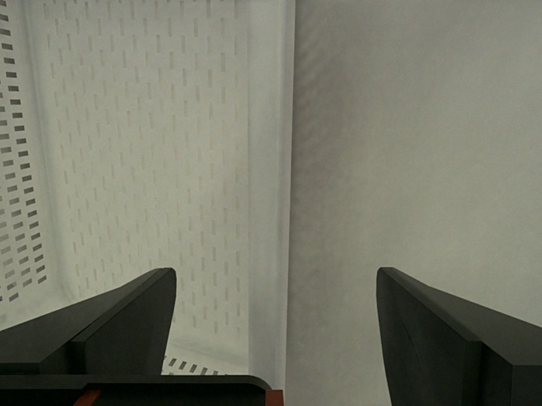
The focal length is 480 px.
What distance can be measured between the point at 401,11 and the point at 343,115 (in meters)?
0.060

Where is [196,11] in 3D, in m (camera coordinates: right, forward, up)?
(-0.044, 0.281, 0.112)

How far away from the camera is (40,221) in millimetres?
369

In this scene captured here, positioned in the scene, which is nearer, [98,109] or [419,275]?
[419,275]

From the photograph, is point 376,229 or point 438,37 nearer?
point 438,37

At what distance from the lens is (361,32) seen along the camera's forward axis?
9.80 inches

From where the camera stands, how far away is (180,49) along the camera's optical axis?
0.958 feet

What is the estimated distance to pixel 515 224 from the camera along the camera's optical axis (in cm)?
24.7

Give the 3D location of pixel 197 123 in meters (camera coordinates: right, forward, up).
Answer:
(-0.047, 0.303, 0.050)

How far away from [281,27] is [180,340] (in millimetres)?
271

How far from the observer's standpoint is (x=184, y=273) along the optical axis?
0.342 metres

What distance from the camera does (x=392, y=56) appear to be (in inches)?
9.71

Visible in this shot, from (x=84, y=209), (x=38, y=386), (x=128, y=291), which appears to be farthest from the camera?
(x=84, y=209)

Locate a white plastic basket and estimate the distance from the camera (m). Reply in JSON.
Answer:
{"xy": [39, 112], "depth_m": 0.350}

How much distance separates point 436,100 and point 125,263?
0.810 feet

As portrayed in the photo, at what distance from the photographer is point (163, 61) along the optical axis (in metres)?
0.299

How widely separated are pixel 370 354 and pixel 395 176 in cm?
11.7

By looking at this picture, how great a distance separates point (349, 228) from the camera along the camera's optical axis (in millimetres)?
283
